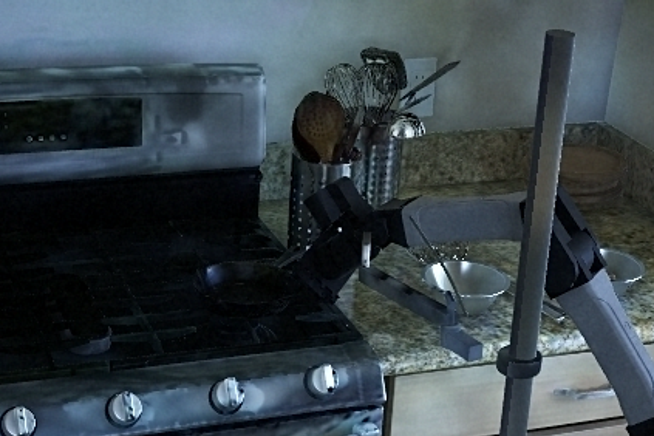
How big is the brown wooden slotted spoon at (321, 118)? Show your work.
Actual size ≈ 10.3 cm
Edges: (306, 95), (340, 145)
Size in the image = √((340 - 306)² + (145 - 95)²) = 60 px
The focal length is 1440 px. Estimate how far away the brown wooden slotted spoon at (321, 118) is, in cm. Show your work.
Depth = focal length × actual size / size in the image = 1440 × 10.3 / 60 = 247.2 cm
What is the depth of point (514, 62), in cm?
275.5
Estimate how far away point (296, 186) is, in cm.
235.7
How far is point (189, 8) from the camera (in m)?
2.475
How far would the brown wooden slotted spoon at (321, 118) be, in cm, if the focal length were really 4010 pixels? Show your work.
Depth = focal length × actual size / size in the image = 4010 × 10.3 / 60 = 688.4 cm
